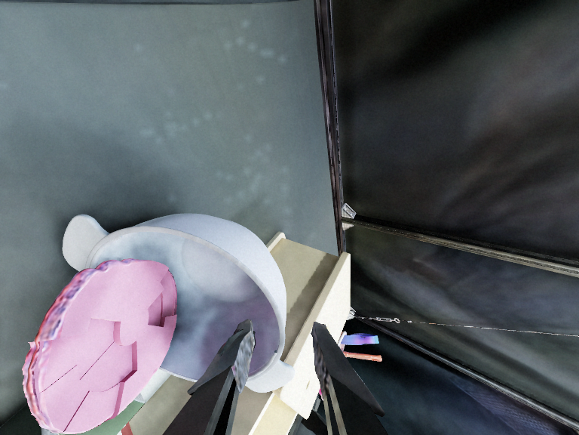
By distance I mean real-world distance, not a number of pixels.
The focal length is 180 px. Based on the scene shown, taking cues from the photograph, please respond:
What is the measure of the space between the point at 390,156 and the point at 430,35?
15.5 centimetres

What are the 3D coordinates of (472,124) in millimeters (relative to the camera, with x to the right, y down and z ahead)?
(247, -126, 246)

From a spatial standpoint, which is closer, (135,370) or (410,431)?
(135,370)

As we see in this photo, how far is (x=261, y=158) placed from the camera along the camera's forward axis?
21.7cm

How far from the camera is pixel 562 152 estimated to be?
221mm

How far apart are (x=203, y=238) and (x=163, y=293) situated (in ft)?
0.299

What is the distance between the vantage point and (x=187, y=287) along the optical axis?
164mm

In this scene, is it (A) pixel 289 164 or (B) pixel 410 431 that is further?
(B) pixel 410 431

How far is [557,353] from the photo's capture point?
409mm

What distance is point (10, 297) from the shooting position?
0.308ft

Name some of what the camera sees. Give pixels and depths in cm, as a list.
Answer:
- pink disc (71, 353): 8.5 cm
- blue utensil (358, 338): 30.0 cm

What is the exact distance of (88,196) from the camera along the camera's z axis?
0.357ft

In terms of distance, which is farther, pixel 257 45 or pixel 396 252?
pixel 396 252

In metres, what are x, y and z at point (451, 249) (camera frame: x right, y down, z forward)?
(0.341, 0.067, 0.382)

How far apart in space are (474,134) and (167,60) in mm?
362

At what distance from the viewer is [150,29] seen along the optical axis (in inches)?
4.51

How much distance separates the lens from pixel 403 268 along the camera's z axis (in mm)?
495

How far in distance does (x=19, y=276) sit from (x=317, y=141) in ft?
1.094
